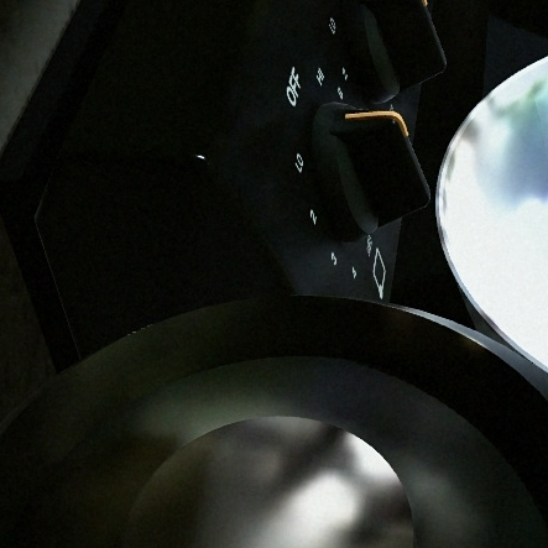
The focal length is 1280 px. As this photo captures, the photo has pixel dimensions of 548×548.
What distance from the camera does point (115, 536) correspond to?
262 mm

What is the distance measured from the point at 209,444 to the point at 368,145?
0.189 metres

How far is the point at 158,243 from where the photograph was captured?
1.247ft

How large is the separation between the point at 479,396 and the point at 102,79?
16.9 cm

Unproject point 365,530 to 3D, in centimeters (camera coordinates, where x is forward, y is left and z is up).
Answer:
(23.7, -1.7, -4.7)

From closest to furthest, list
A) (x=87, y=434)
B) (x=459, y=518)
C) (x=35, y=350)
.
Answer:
(x=459, y=518), (x=87, y=434), (x=35, y=350)

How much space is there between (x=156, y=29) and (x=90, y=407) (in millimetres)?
159

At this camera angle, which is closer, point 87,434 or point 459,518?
point 459,518

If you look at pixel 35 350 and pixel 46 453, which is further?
pixel 35 350

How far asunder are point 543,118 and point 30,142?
0.266 meters

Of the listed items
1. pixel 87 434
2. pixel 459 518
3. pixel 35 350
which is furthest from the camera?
pixel 35 350

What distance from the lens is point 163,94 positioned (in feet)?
1.229

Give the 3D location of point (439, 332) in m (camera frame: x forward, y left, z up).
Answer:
(0.275, -0.036, -0.013)

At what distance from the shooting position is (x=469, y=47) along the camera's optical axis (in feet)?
2.738

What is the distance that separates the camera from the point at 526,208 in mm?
621

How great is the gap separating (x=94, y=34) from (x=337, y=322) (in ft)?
0.842

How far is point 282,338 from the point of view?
0.945 feet

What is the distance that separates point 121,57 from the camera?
1.280ft

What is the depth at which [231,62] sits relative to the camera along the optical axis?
1.264ft

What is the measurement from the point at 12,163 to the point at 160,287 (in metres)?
0.090

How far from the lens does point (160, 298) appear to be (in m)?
0.399

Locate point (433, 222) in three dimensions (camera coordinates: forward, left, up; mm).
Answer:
(721, -91, 29)
